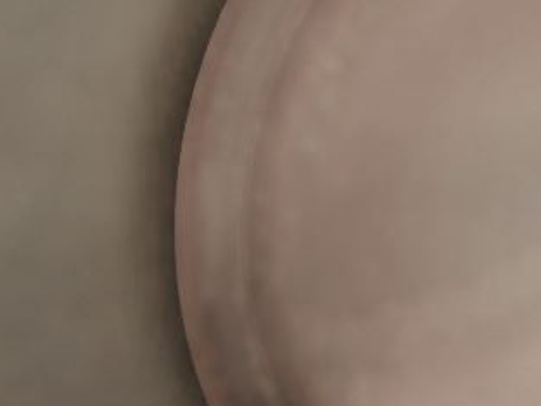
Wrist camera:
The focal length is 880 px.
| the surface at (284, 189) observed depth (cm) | 17 |
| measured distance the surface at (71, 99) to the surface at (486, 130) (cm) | 9 |
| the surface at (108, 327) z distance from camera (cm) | 17 |
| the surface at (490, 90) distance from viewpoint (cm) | 19 |
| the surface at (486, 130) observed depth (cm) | 19 |
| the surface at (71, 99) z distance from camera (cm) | 16 |
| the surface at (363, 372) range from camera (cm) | 19 |
